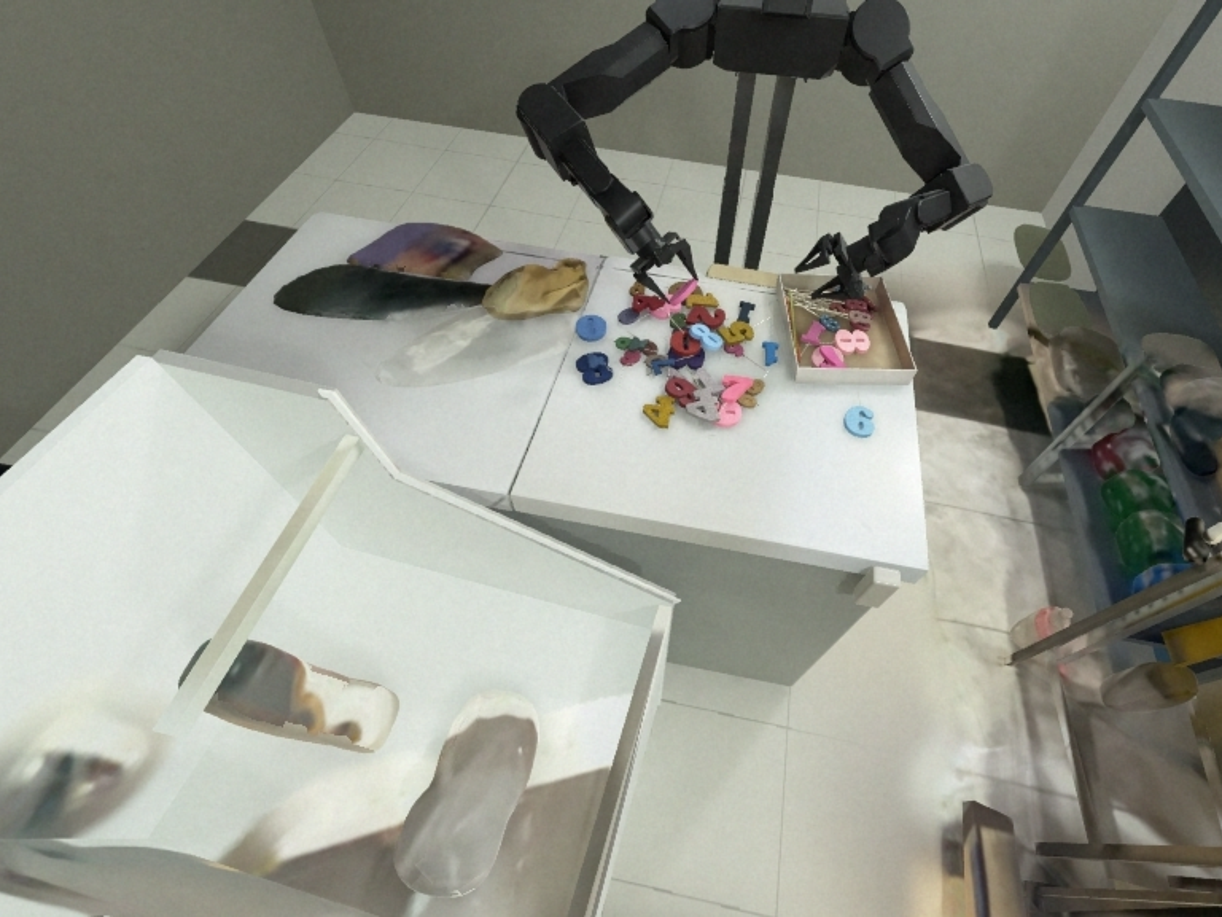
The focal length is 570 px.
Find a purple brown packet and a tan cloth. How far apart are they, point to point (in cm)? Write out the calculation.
Purple brown packet: at (447, 260), depth ≈ 130.2 cm
Tan cloth: at (511, 293), depth ≈ 120.7 cm
Offset across the image ≈ 20.1 cm
Depth offset = 130.2 - 120.7 = 9.5 cm
Distance = √(offset across the image² + depth offset²) = √(20.1² + 9.5²) = 22.2 cm
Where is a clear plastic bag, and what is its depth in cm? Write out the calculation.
Pixel: (521, 336)
Opposite edges: (375, 370), (577, 315)
Apparent size = √((577 - 375)² + (370 - 315)²) = 209 px
Real size ≈ 41.6 cm
Distance from the camera = focal length × real size / apparent size = 570 × 41.6 / 209 = 113.5 cm
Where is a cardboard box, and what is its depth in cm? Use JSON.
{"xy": [896, 366], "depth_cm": 120.8}
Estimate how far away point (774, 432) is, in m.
1.10
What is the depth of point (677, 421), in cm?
110.1
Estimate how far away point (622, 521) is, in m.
1.00
